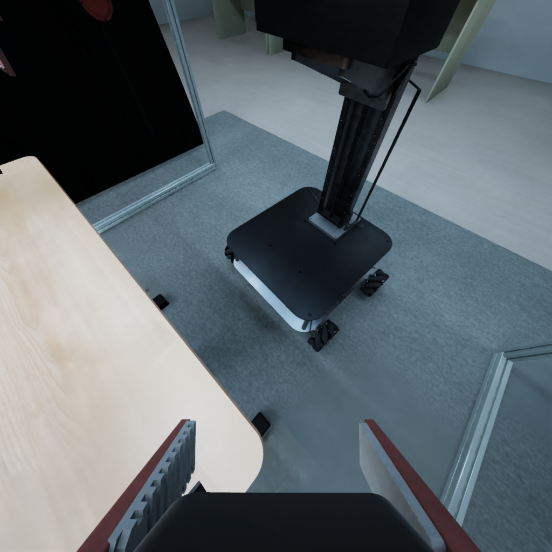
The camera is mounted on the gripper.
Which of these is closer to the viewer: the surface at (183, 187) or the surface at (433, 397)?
The surface at (433, 397).

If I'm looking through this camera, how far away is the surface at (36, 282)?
11.8 inches.

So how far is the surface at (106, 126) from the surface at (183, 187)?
20.9 inches.

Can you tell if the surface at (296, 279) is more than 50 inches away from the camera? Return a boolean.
False

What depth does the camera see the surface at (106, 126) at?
50.1 inches.

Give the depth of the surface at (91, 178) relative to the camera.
53.7 inches.

